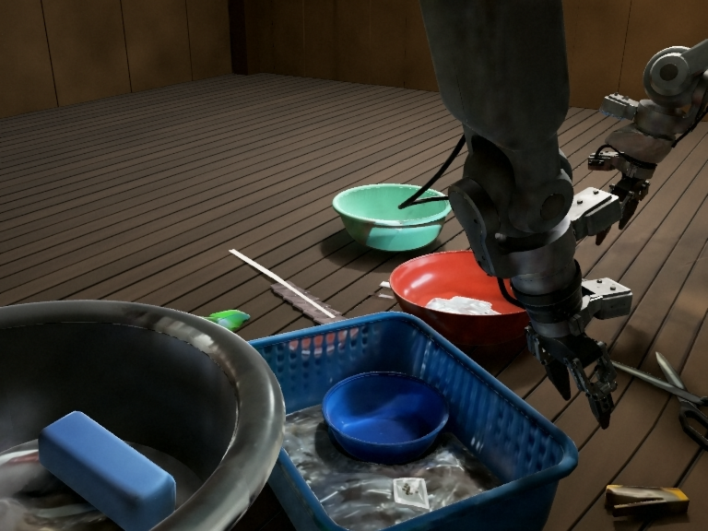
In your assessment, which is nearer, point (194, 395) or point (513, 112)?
point (513, 112)

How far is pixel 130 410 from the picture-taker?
73.7 centimetres

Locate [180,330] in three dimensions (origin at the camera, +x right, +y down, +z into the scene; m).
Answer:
(-0.166, 0.062, 0.692)

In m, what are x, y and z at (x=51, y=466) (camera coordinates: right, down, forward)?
(-0.270, 0.179, 0.643)

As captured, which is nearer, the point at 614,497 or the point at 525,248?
the point at 525,248

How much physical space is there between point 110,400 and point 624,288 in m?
0.54

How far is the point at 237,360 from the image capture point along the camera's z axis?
24.96 inches

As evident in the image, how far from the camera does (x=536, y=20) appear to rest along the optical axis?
50.9 centimetres

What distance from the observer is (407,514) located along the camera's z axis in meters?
0.83

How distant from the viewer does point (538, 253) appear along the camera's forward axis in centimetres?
65.3

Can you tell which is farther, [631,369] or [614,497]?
[631,369]

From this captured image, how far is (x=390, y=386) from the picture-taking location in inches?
41.08

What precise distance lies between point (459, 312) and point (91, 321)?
713 mm

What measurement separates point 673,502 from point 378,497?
35.0 cm

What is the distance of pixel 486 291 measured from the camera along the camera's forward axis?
1370 mm

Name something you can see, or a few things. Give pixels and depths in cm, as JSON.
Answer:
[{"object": "blue glasses case", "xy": [114, 483], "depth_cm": 59.2}, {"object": "scissors", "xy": [673, 376], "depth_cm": 113.3}, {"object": "stapler", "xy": [617, 498], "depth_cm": 86.7}, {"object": "blue bowl", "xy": [367, 420], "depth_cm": 102.3}, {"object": "grey-brown layered strip", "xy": [300, 295], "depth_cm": 138.5}]

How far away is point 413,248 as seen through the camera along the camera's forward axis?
1591mm

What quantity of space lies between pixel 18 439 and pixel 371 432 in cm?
45.3
